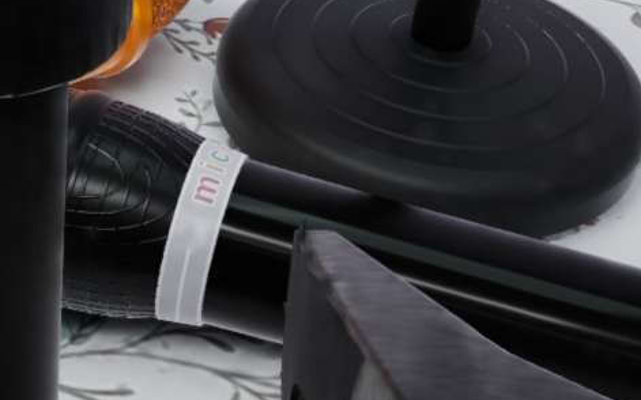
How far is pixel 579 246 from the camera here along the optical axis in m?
0.296

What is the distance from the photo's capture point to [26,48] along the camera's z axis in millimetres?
82

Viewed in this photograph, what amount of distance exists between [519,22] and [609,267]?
11.7cm

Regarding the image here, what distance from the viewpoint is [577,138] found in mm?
299

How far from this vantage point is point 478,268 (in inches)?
9.00

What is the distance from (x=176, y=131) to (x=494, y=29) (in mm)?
121

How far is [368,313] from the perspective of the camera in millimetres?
76

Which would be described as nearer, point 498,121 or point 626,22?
point 498,121

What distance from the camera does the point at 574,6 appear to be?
15.46 inches

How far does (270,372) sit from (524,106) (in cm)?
10.0

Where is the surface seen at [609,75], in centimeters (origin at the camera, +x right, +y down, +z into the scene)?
(7.4, -3.2, 32.4)

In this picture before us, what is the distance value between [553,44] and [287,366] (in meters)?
0.243

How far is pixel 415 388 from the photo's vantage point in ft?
0.201

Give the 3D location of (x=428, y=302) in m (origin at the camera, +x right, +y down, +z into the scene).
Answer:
(0.007, 0.007, 0.080)

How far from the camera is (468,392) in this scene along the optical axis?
6.1cm

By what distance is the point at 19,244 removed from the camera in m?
0.099

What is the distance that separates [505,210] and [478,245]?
0.175 ft

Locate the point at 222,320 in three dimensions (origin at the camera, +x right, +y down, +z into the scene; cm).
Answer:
(-1.9, 2.4, 23.5)
